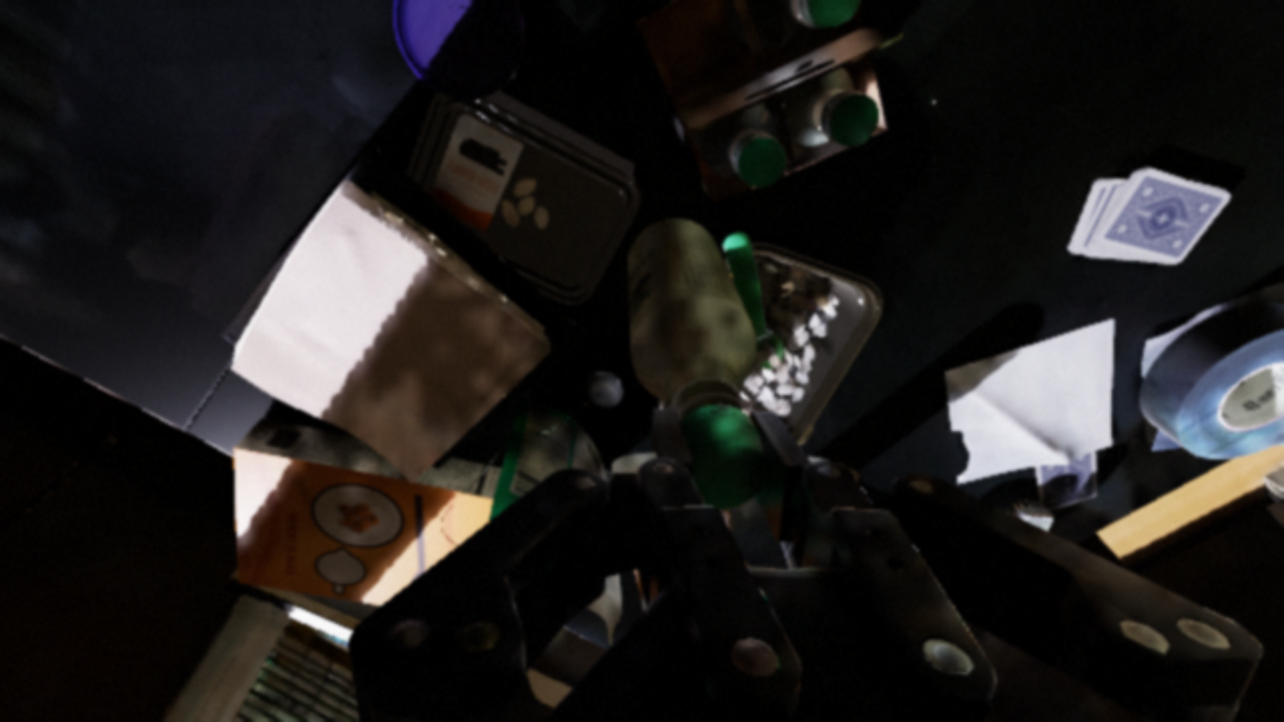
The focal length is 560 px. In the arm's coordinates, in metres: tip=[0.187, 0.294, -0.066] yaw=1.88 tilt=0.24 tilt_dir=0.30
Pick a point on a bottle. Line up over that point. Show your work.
Bottle: at (687, 347)
Where the gripper would land: (705, 415)
Gap right in the image ≈ -0.007 m
Gap up in the image ≈ 0.016 m
Image right, in the arm's axes = (cos(yaw), sin(yaw)) = (cos(1.88), sin(1.88)) = (-0.304, 0.953)
Image up, in the arm's axes = (-sin(yaw), cos(yaw)) = (-0.953, -0.304)
Move = gap right × image right + gap up × image up = -0.007 × (-0.304, 0.953) + 0.016 × (-0.953, -0.304) = (-0.013, -0.012) m
Goal = tip + move = (0.187, 0.294) + (-0.013, -0.012) = (0.174, 0.282) m
Distance to move = √((-0.013)² + (-0.012)²) = 0.018 m
Lined up before moving (within 0.02 m)? 0.018 < 0.02, so yes
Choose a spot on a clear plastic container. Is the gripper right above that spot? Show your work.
Clear plastic container: at (460, 169)
Where the gripper would land: (705, 415)
Gap right in the image ≈ -0.155 m
Gap up in the image ≈ 0.003 m
Image right, in the arm's axes = (cos(yaw), sin(yaw)) = (cos(1.88), sin(1.88)) = (-0.304, 0.953)
Image up, in the arm's axes = (-sin(yaw), cos(yaw)) = (-0.953, -0.304)
Move = gap right × image right + gap up × image up = -0.155 × (-0.304, 0.953) + 0.003 × (-0.953, -0.304) = (0.044, -0.149) m
Goal = tip + move = (0.187, 0.294) + (0.044, -0.149) = (0.231, 0.145) m
Distance to move = √(0.044² + (-0.149)²) = 0.155 m
Lined up (within 0.02 m)? 0.155 ≥ 0.02, so no
